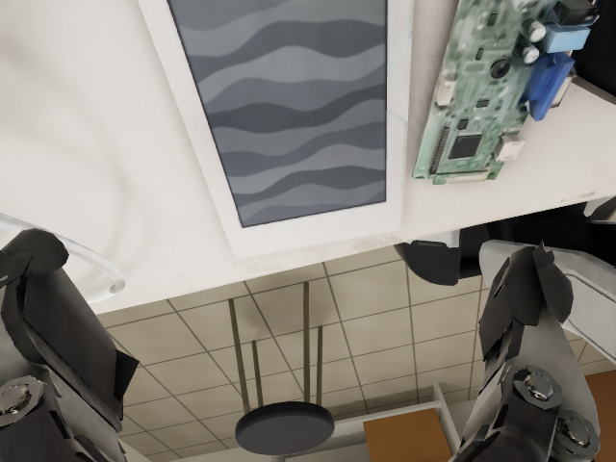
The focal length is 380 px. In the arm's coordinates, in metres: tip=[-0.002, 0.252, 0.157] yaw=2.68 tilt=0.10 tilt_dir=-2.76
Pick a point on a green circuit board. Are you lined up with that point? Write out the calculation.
Green circuit board: at (517, 37)
Going straight down, the gripper lands at: (280, 124)
Error right in the picture ≈ 0.106 m
Error up in the picture ≈ 0.038 m
Picture right, in the arm's axes = (cos(yaw), sin(yaw)) = (cos(2.68), sin(2.68)) = (-0.895, 0.445)
Picture up, in the arm's axes = (-sin(yaw), cos(yaw)) = (-0.445, -0.895)
Move = error right × picture right + error up × picture up = 0.106 × (-0.895, 0.445) + 0.038 × (-0.445, -0.895) = (-0.112, 0.013) m
Target = tip + move = (-0.002, 0.252) + (-0.112, 0.013) = (-0.114, 0.265) m
Distance to move = √((-0.112)² + 0.013²) = 0.113 m
Lined up (within 0.02 m)? 0.113 ≥ 0.02, so no
